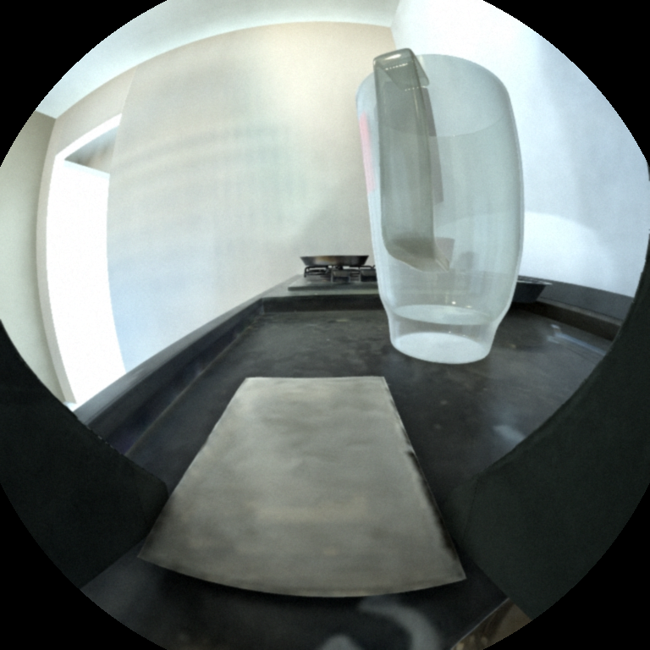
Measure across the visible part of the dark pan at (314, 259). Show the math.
Physical span ≈ 17.3 cm
Opposite edges: (302, 260), (366, 260)
Span in pixels = 366 - 302 = 64 px
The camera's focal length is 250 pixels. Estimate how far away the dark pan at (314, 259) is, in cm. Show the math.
Depth = focal length · physical span / span in pixels = 250 · 17.3 / 64 = 67.6 cm
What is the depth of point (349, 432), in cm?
8.6
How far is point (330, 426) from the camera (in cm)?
9.0
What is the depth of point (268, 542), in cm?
4.3
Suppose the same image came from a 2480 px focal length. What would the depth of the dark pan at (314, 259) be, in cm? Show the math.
Depth = focal length · physical span / span in pixels = 2480 · 17.3 / 64 = 670.4 cm
